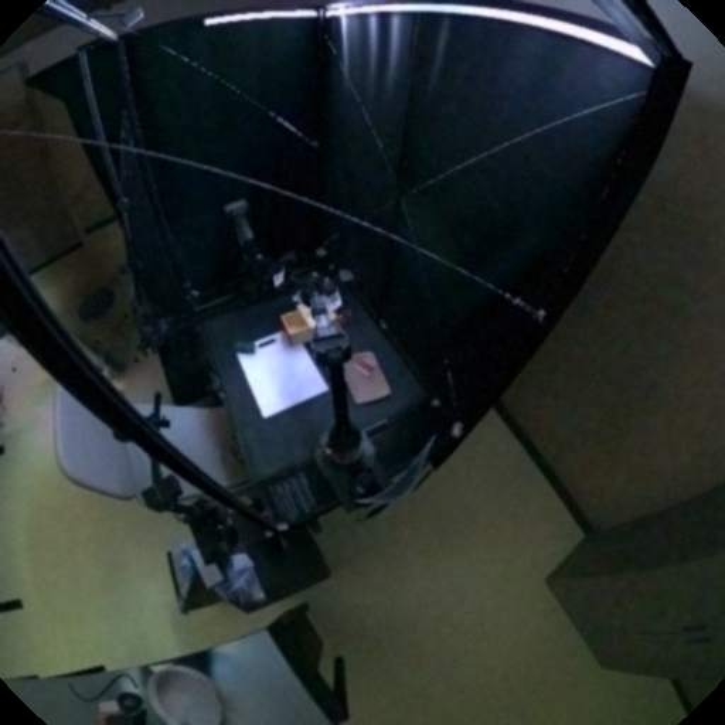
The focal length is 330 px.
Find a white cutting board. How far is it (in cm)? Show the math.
Pixel: (272, 378)
Edges: (249, 385), (311, 357)
Size in pixels = sqrt((311 - 249)^2 + (385 - 357)^2) = 68 px
Real size ≈ 28.0 cm
Distance = focal length * real size / size in pixels = 330 * 28.0 / 68 = 135.9 cm
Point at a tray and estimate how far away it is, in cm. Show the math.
Pixel: (356, 380)
Edges: (348, 384), (380, 370)
Size in pixels = sqrt((380 - 348)^2 + (384 - 370)^2) = 35 px
Real size ≈ 14.5 cm
Distance = focal length * real size / size in pixels = 330 * 14.5 / 35 = 136.7 cm
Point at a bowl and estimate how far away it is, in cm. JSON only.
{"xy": [204, 698], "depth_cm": 47.2}
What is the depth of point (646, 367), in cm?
104.9
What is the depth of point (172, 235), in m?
1.224
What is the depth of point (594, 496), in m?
1.518
